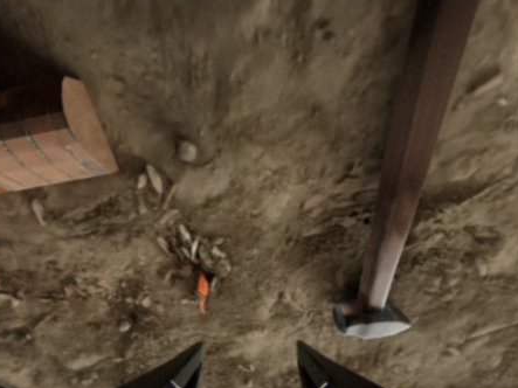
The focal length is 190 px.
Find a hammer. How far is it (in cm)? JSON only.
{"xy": [419, 115], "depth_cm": 13.0}
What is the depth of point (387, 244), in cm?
16.8
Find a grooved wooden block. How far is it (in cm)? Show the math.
Pixel: (4, 134)
Edge pixels: (16, 86), (35, 186)
Size in pixels = √((35 - 16)² + (186 - 86)²) = 102 px
Real size ≈ 7.7 cm
Distance from the camera = focal length × real size / size in pixels = 190 × 7.7 / 102 = 14.3 cm
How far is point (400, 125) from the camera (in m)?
0.137
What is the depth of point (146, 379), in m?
0.083
